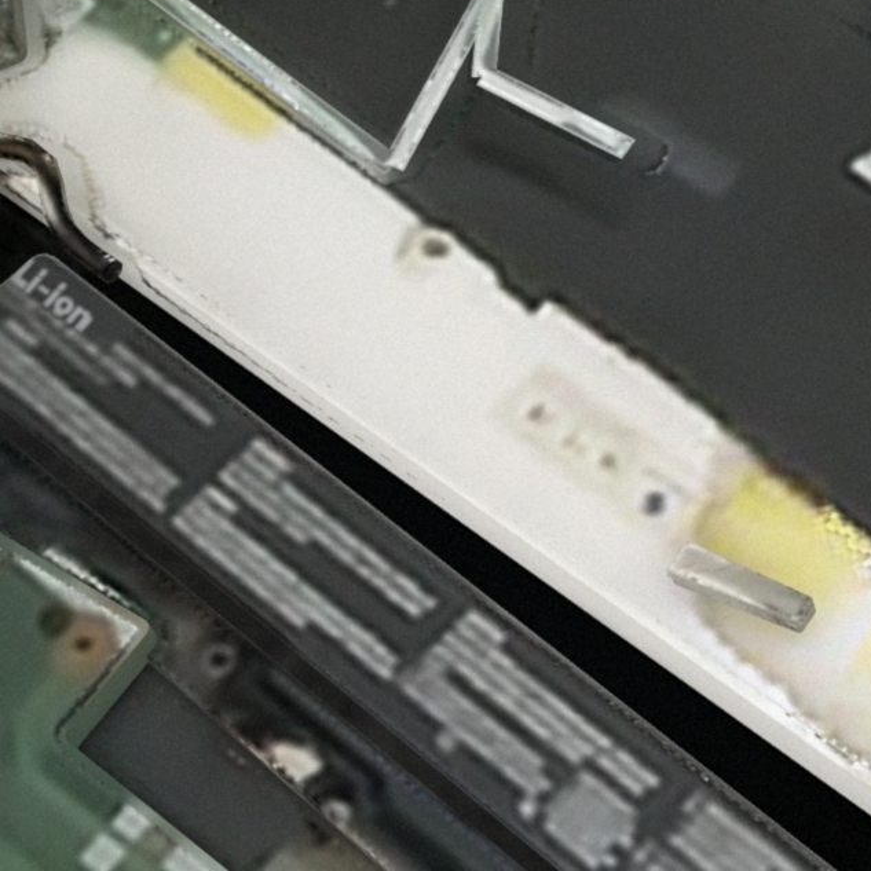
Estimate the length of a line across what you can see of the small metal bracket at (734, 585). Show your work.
Actual size ~ 2.2 cm
Opposite edges: (675, 559), (810, 619)
Size in pixels = sqrt((810 - 675)**2 + (619 - 559)**2) = 148 px
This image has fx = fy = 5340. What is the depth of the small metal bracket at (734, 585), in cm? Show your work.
Distance from the camera = focal length * actual size / size in pixels = 5340 * 2.2 / 148 = 79.4 cm
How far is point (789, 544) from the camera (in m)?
0.774
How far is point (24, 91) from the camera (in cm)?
83.6
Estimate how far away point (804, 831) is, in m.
0.761
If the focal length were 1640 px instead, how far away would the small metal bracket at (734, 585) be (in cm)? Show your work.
Distance from the camera = focal length * actual size / size in pixels = 1640 * 2.2 / 148 = 24.4 cm
